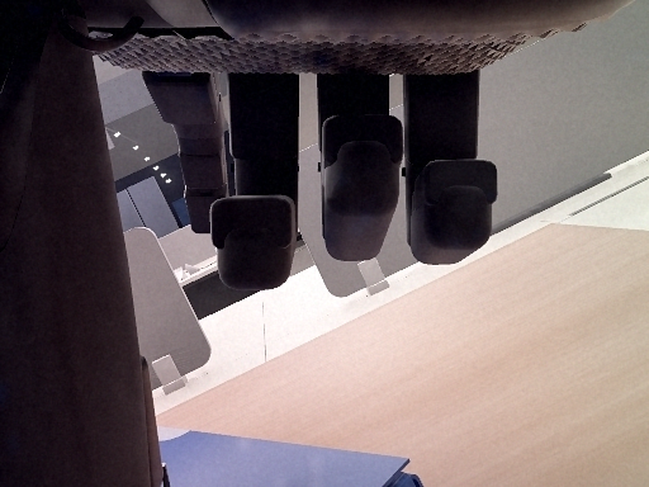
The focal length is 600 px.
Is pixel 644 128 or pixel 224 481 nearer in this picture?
pixel 224 481

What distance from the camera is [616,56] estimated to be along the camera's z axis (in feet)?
3.905

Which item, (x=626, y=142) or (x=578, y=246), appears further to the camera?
(x=626, y=142)

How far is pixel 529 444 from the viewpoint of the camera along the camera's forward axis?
0.718 ft

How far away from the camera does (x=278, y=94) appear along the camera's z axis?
0.432ft

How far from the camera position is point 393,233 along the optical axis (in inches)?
45.87

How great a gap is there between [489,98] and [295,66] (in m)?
1.134

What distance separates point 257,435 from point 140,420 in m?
0.287

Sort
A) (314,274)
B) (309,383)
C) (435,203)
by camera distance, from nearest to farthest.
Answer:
(435,203)
(309,383)
(314,274)

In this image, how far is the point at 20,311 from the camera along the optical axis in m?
0.049

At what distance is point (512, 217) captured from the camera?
1213mm

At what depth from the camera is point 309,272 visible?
179.9 cm

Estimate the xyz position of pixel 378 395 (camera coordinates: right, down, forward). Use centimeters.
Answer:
(2.9, 8.2, 32.3)

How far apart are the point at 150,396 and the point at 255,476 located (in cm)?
13.1

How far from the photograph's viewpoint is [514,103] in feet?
3.850

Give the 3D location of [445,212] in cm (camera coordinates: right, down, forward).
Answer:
(2.2, -0.6, 10.8)

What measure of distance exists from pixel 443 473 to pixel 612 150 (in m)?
1.148

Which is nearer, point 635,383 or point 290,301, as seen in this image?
point 635,383

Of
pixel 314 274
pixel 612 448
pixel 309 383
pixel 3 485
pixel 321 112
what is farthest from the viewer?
pixel 314 274

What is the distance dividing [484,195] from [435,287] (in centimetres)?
37.7

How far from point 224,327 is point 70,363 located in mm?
1515

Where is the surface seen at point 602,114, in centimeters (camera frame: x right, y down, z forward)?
(55.6, -25.7, 119.6)

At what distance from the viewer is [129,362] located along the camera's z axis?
69 millimetres
